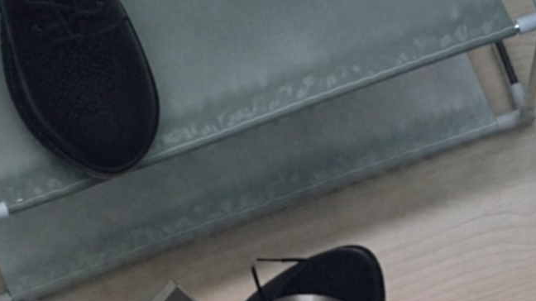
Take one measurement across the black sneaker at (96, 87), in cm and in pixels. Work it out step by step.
Real size ≈ 10.9 cm
Opposite edges: (8, 91), (156, 85)
Size in pixels = √((156 - 8)² + (91 - 85)²) = 148 px
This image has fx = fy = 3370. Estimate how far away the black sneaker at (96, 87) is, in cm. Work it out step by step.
Distance from the camera = focal length · real size / size in pixels = 3370 · 10.9 / 148 = 248.2 cm
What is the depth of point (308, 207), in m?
2.66
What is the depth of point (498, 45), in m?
2.70
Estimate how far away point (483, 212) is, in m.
2.67
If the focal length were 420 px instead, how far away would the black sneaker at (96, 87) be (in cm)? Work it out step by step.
Distance from the camera = focal length · real size / size in pixels = 420 · 10.9 / 148 = 30.9 cm
